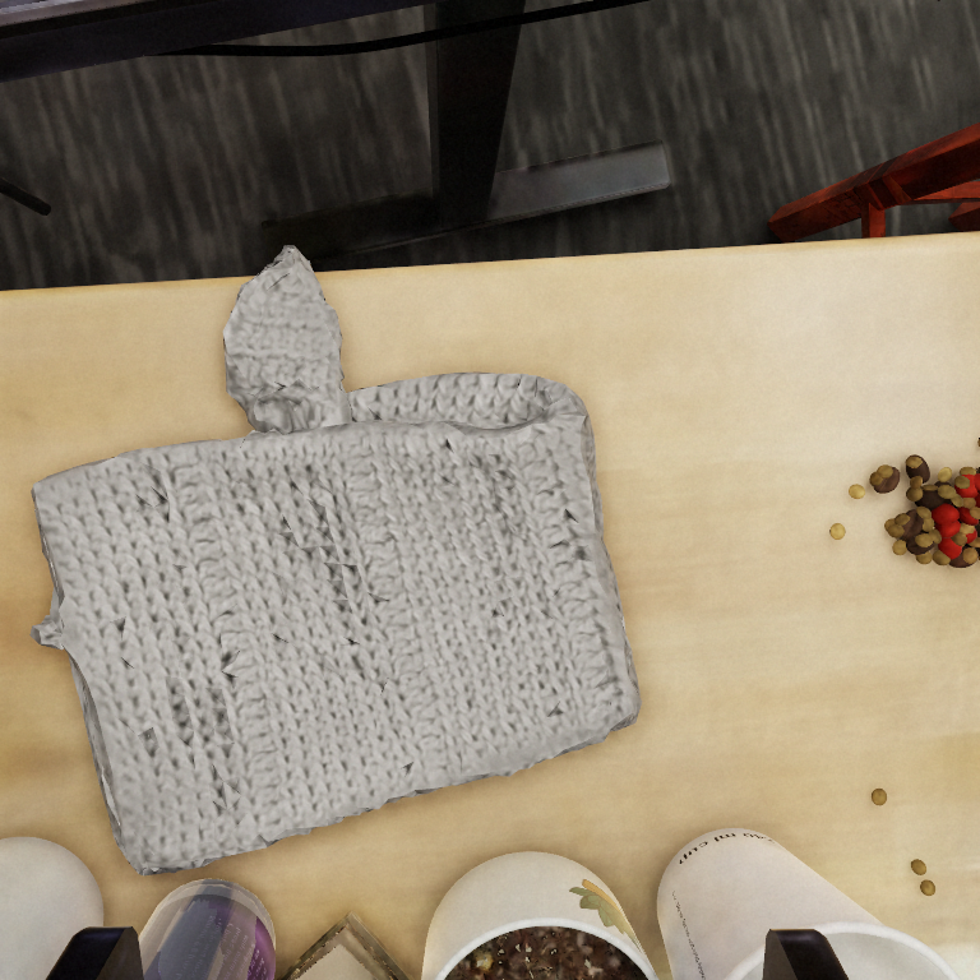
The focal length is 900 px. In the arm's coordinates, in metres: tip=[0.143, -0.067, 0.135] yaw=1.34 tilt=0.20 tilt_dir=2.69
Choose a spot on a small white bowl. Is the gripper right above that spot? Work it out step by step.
Small white bowl: at (518, 882)
Spot straight below the gripper: (451, 644)
Gap right in the image ≈ 0.022 m
Gap up in the image ≈ -0.075 m
Image right, in the arm's axes = (cos(yaw), sin(yaw)) = (cos(1.34), sin(1.34)) = (0.229, 0.973)
Image up, in the arm's axes = (-sin(yaw), cos(yaw)) = (-0.973, 0.229)
Move = gap right × image right + gap up × image up = 0.022 × (0.229, 0.973) + (-0.075) × (-0.973, 0.229) = (0.078, 0.004) m
Target = tip + move = (0.143, -0.067) + (0.078, 0.004) = (0.221, -0.063) m
Length of the move = √(0.078² + 0.004²) = 0.078 m
Lined up (within 0.02 m)? 0.078 ≥ 0.02, so no
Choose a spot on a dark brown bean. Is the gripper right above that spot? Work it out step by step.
Dark brown bean: at (911, 522)
Spot straight below the gripper: (451, 644)
Gap right in the image ≈ 0.165 m
Gap up in the image ≈ 0.042 m
Image right, in the arm's axes = (cos(yaw), sin(yaw)) = (cos(1.34), sin(1.34)) = (0.229, 0.973)
Image up, in the arm's axes = (-sin(yaw), cos(yaw)) = (-0.973, 0.229)
Move = gap right × image right + gap up × image up = 0.165 × (0.229, 0.973) + 0.042 × (-0.973, 0.229) = (-0.003, 0.170) m
Target = tip + move = (0.143, -0.067) + (-0.003, 0.170) = (0.140, 0.103) m
Length of the move = √((-0.003)² + 0.170²) = 0.170 m
Lined up (within 0.02 m)? 0.170 ≥ 0.02, so no
